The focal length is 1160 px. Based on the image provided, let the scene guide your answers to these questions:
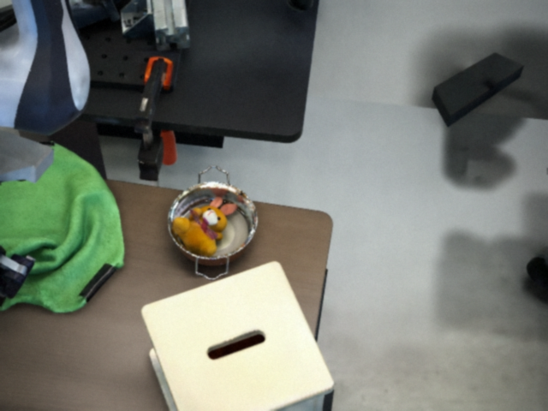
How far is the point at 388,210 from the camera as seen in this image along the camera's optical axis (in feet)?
7.097

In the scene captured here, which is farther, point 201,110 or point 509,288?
point 509,288

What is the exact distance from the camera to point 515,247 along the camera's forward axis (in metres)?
2.131

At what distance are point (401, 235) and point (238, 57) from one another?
0.817 m

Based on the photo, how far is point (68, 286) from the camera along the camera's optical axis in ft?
4.185

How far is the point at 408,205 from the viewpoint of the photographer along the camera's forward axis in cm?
216.9

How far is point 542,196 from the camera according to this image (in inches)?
86.10

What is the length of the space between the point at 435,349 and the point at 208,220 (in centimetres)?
85.5

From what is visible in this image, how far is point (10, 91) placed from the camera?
3.280 ft

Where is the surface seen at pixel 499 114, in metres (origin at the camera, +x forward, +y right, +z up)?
(2.279, 0.443, 0.179)

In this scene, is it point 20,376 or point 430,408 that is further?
point 430,408

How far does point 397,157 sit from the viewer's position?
7.289 ft

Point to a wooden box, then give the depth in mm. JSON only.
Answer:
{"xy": [232, 300], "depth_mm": 1154}

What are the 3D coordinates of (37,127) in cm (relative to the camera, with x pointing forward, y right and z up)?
(102.2, -20.8, 6.9)

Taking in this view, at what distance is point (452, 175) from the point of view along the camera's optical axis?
2205 millimetres

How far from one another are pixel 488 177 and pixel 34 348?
46.67 inches

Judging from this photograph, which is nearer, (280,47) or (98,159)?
(280,47)

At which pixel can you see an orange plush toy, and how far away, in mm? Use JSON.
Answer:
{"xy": [204, 226], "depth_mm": 1271}

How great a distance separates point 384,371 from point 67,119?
110.3cm
